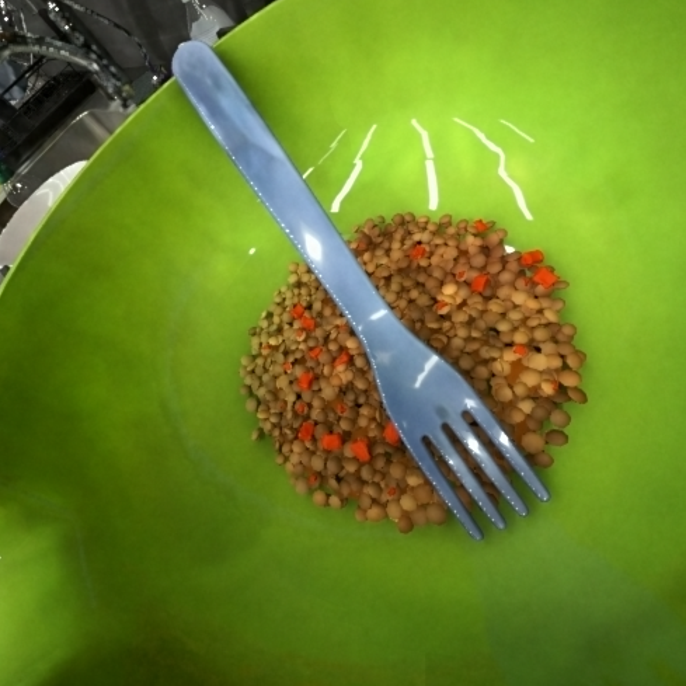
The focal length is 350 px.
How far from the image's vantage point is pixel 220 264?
14.7cm

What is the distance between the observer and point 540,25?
0.319 ft

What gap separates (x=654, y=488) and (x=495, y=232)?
82mm

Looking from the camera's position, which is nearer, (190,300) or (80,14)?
(190,300)

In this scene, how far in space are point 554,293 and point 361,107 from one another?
0.098 m

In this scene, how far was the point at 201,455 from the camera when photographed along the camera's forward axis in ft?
0.383

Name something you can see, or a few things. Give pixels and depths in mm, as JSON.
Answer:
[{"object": "drying rack", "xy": [24, 128], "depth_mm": 771}, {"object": "blue fork", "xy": [420, 379], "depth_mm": 101}]

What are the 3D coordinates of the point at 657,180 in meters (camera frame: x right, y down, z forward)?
(0.078, -0.042, 0.094)

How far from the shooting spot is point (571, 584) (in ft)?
0.247

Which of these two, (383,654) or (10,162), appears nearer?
(383,654)

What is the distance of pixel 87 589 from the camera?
2.84 inches

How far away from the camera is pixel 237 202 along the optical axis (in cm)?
14.5

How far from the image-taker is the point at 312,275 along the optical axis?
0.149 metres

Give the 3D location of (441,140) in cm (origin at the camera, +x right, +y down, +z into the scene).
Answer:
(3.6, -7.7, 13.2)

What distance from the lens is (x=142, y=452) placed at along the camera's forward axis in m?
0.107

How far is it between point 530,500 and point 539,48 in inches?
4.84

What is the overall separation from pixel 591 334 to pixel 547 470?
39mm

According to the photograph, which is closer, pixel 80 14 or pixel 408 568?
pixel 408 568
